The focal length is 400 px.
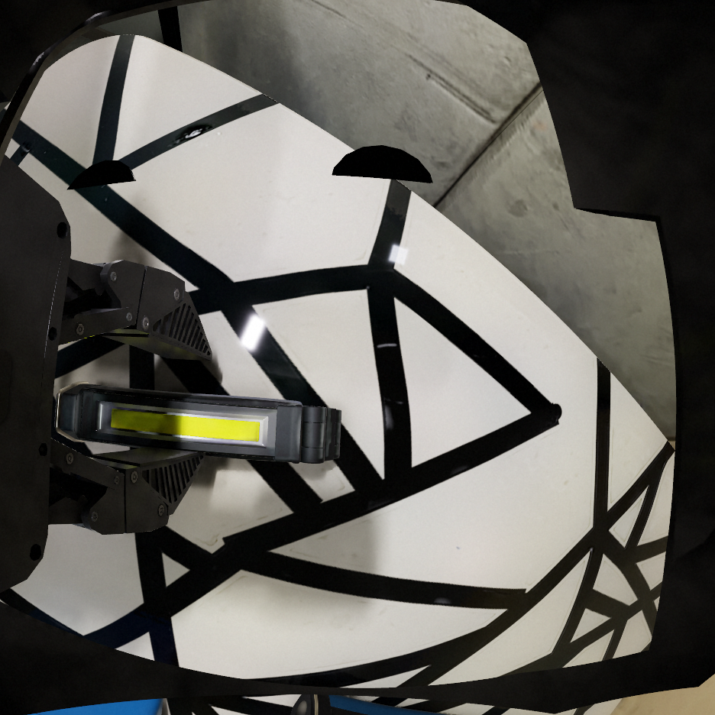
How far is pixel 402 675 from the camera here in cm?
22.4

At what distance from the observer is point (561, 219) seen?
329 millimetres

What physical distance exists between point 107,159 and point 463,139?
1.035 ft

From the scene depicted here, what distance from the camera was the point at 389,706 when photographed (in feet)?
0.690

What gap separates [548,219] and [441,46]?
0.189 meters

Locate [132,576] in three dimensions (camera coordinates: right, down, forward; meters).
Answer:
(-0.144, 0.141, 0.199)

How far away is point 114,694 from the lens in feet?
0.030

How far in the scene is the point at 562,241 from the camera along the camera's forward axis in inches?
13.65

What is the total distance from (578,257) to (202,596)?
0.430m

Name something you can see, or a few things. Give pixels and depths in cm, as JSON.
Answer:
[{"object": "work light", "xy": [143, 412], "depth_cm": 17.6}]

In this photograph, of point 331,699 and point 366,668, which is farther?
point 366,668

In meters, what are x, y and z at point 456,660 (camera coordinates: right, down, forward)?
(0.077, 0.229, 0.233)

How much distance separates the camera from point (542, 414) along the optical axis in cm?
27.2

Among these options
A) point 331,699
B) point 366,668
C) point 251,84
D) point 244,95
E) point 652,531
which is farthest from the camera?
point 251,84

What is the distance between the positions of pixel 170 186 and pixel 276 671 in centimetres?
34.4

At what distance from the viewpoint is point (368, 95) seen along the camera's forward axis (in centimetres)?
35.9

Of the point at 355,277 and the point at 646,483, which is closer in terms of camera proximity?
the point at 355,277

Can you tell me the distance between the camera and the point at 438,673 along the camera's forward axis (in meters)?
0.229
